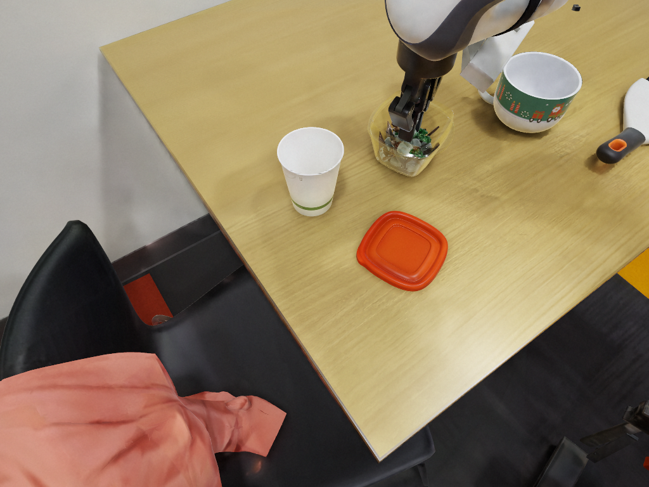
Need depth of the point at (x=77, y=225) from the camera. 598 millimetres
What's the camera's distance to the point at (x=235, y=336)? 846 millimetres
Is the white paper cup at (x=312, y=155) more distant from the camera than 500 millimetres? Yes
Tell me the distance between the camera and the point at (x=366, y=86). 822 millimetres
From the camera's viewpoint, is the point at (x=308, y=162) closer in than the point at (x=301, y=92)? Yes
